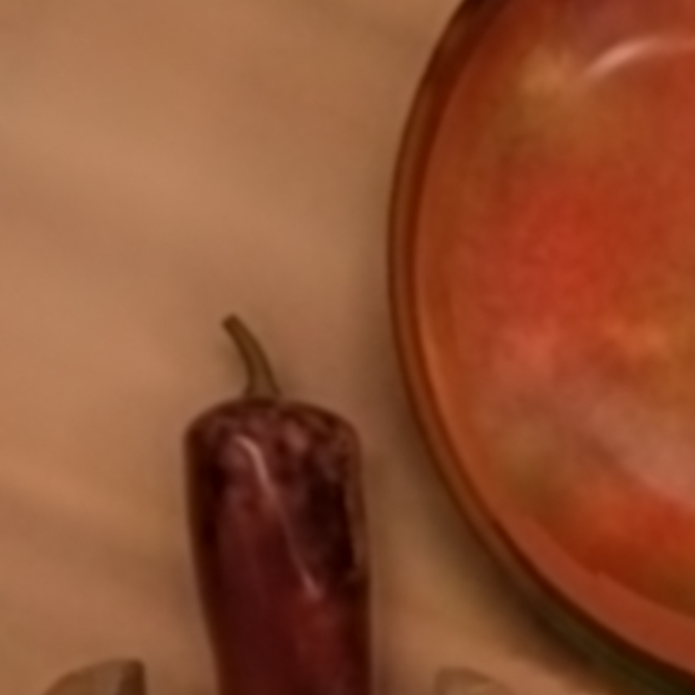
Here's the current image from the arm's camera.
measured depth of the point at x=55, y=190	9.5 in
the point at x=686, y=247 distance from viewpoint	9.6 in
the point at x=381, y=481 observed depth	9.3 in
